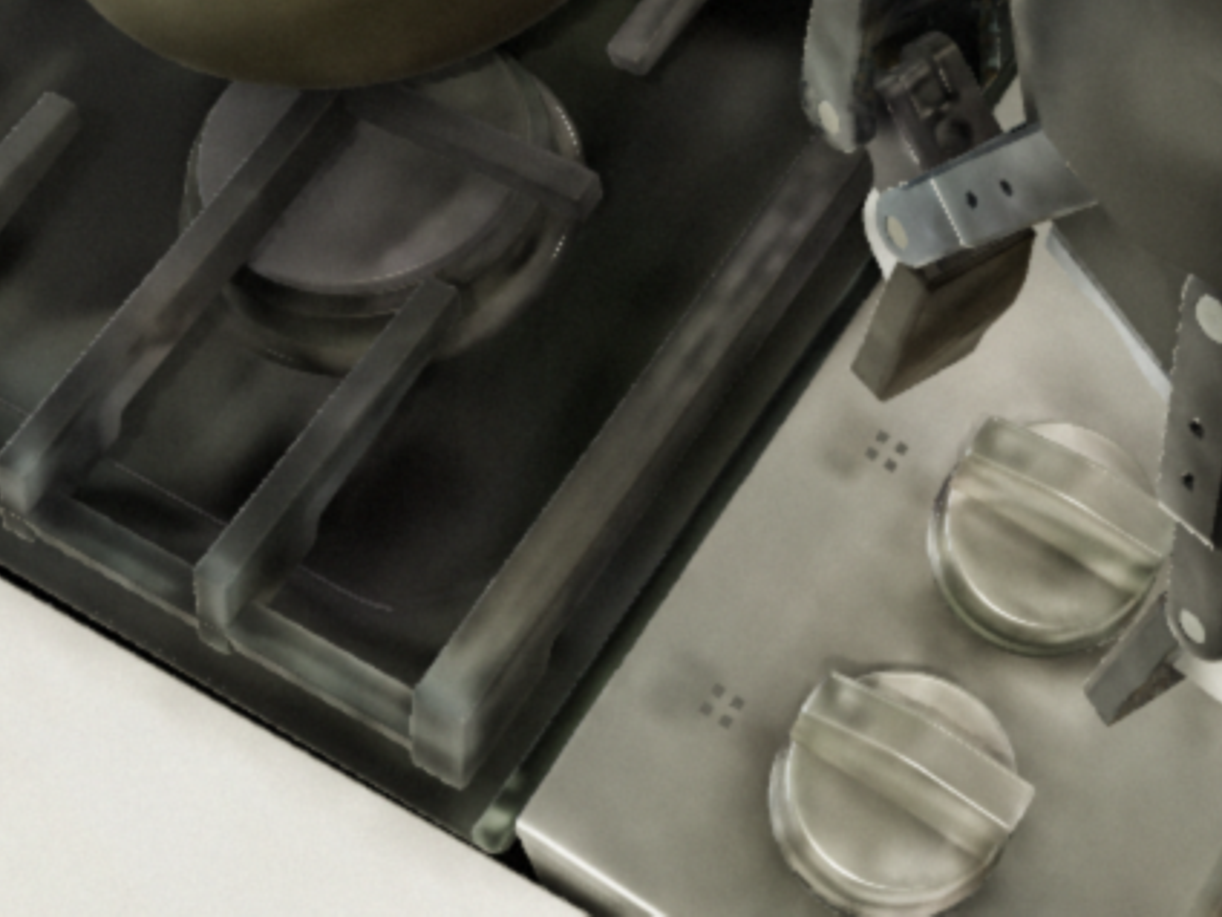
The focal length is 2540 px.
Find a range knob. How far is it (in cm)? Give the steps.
Location: (912, 745)
Edges: (838, 908), (950, 682)
Apparent size = sqrt((950 - 838)^2 + (908 - 682)^2) = 252 px
Actual size: about 5.3 cm
Depth = focal length * actual size / apparent size = 2540 * 5.3 / 252 = 53.4 cm
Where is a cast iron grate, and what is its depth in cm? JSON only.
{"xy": [197, 263], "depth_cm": 60.7}
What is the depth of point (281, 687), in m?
0.572
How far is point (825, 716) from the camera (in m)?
0.515
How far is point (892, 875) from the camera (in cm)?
52.2
